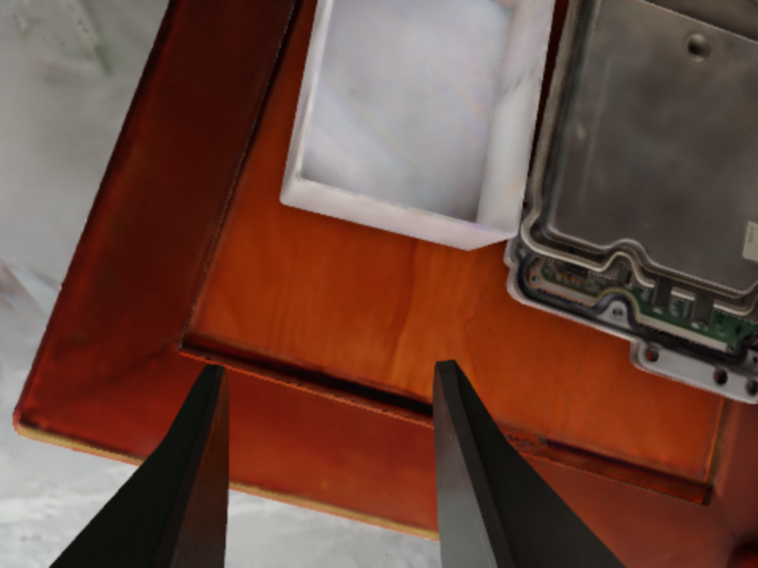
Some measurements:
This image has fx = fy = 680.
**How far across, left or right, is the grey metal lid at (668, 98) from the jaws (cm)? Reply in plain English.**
Compared with the fingertips, the grey metal lid sits off to the side by 17.3 cm right.

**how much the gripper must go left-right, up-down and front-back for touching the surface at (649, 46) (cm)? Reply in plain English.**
Measured from the fingertips in the gripper frame, the surface at (649, 46) lies 16.4 cm right, 4.3 cm up and 23.4 cm forward.

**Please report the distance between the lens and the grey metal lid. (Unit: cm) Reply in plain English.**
The camera's distance to the grey metal lid comes out to 34.5 cm.

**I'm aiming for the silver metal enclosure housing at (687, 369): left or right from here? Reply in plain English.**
Relative to the end effector, the silver metal enclosure housing falls on the right.

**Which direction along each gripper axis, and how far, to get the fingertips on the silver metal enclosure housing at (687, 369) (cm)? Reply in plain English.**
The hand-frame displacement from the fingertips to the silver metal enclosure housing at (687, 369) is 18.1 cm right, 9.9 cm down and 15.0 cm forward.

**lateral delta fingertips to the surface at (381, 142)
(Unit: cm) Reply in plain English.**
To line the gripper up with the surface at (381, 142), it needs to move 2.7 cm right.

